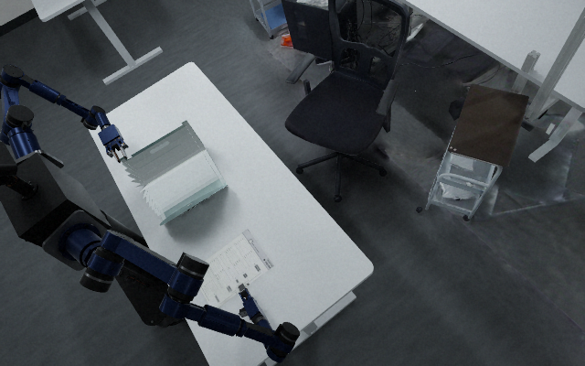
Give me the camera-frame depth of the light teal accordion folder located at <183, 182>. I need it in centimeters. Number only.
167

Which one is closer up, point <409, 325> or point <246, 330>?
point <246, 330>

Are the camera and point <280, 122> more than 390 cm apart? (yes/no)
no

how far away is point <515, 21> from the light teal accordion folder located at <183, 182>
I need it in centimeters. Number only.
184

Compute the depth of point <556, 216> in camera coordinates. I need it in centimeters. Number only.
215

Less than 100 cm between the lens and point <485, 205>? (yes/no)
no

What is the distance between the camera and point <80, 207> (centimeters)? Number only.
127

